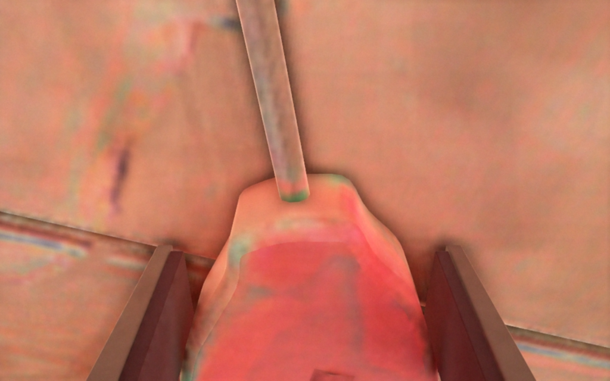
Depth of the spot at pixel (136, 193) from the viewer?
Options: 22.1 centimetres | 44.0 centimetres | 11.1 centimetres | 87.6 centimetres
11.1 centimetres

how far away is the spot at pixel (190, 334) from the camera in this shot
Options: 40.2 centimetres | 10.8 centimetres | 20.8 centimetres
10.8 centimetres

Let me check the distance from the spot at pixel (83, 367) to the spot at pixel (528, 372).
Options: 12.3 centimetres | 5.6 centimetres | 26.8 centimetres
12.3 centimetres

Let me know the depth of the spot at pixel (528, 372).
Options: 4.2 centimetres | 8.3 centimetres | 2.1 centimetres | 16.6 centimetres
8.3 centimetres

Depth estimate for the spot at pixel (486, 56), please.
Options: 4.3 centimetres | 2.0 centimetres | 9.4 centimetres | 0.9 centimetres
9.4 centimetres

